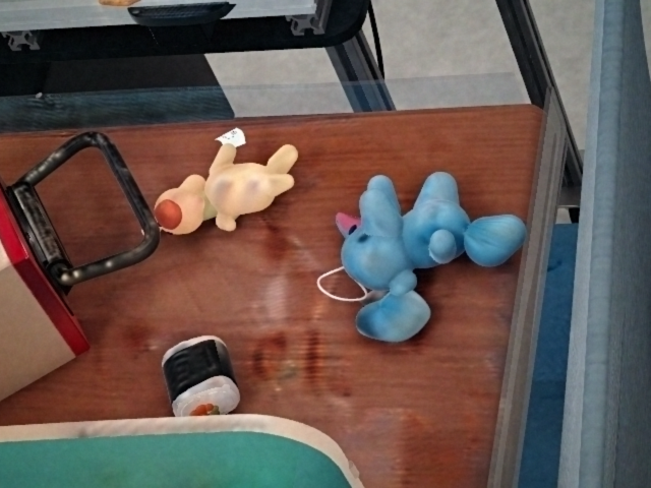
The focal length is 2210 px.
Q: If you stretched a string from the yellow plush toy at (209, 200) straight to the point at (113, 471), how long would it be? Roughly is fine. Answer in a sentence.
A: The point at (113, 471) lies at a distance from the yellow plush toy at (209, 200) of about 28cm.
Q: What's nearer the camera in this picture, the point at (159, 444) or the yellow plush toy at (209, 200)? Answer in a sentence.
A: Checking the point at (159, 444) against the yellow plush toy at (209, 200), the one with less depth is the point at (159, 444).
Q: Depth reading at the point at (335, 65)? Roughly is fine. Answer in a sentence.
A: The z-distance from the camera to the point at (335, 65) is 132cm.
